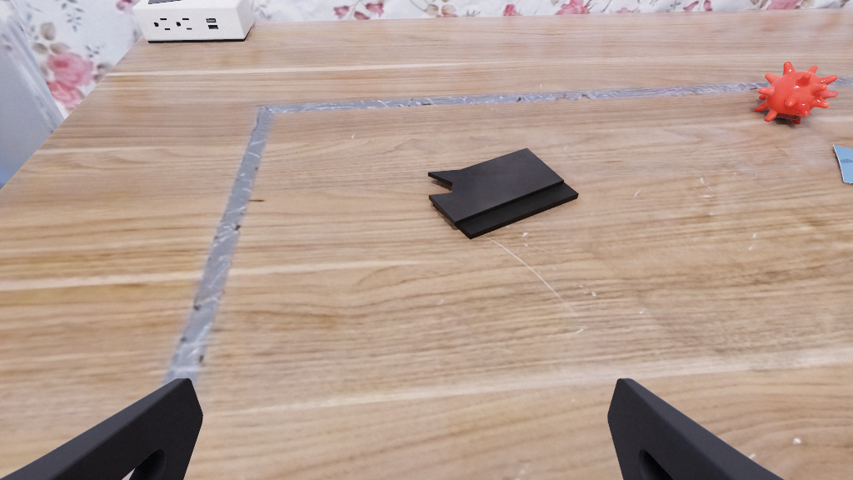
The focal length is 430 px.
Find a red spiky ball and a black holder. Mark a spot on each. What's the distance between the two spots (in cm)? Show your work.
Red spiky ball: at (781, 99), depth ≈ 46.8 cm
Black holder: at (491, 199), depth ≈ 37.1 cm
Difference across the image ≈ 35.4 cm
Depth difference = 46.8 - 37.1 = 9.7 cm
Distance = sqrt(difference across the image^2 + depth difference^2) = sqrt(35.4^2 + 9.7^2) = 36.7 cm
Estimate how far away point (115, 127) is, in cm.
46.2
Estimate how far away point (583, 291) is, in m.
0.32
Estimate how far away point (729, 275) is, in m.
0.33
